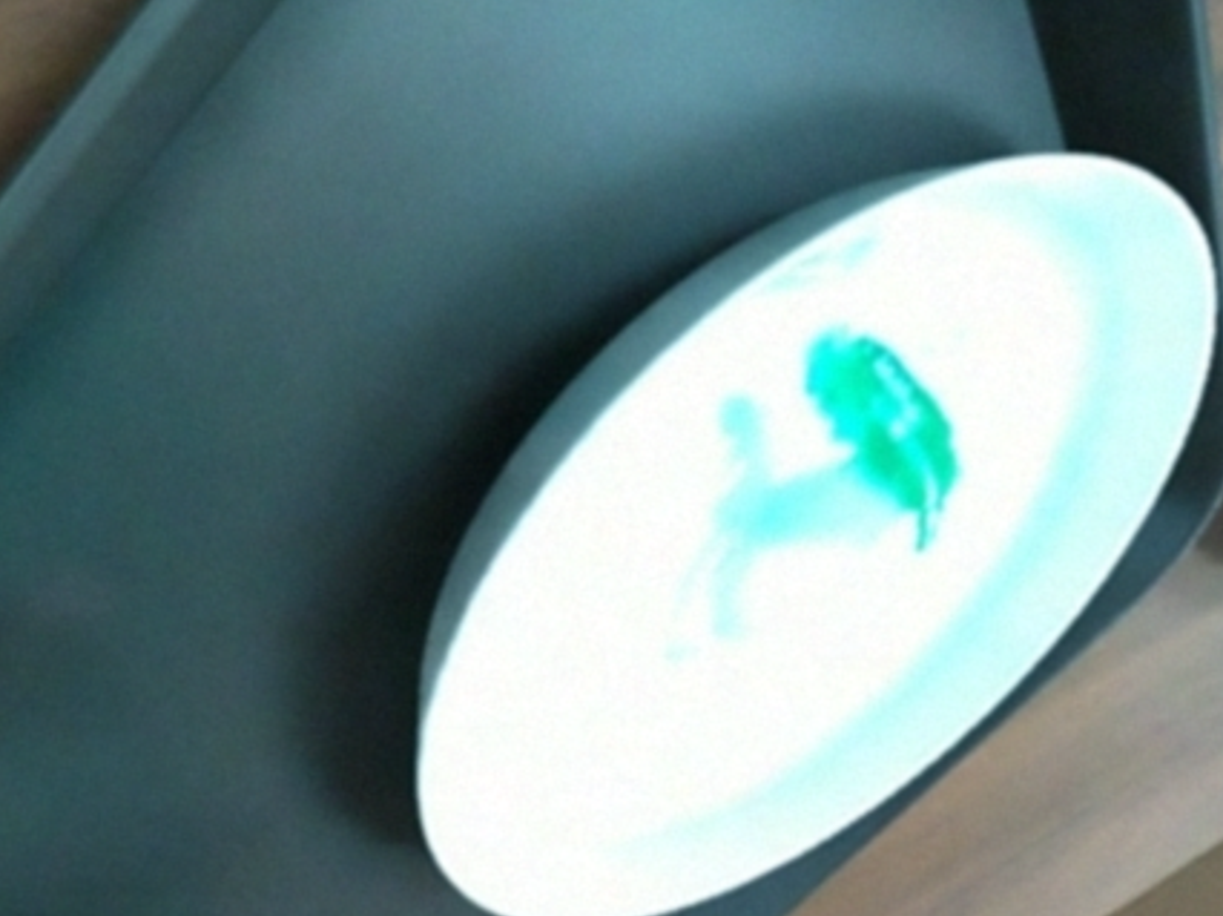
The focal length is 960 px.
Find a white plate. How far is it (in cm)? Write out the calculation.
Pixel: (842, 446)
Endpoints: (448, 877), (1149, 175)
Apparent size = sqrt((1149 - 448)^2 + (877 - 175)^2) = 992 px
True size: about 17.6 cm
Distance from the camera = focal length * true size / apparent size = 960 * 17.6 / 992 = 17.0 cm
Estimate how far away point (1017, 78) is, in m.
0.162
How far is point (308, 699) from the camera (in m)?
0.174
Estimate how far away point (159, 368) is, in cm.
12.5
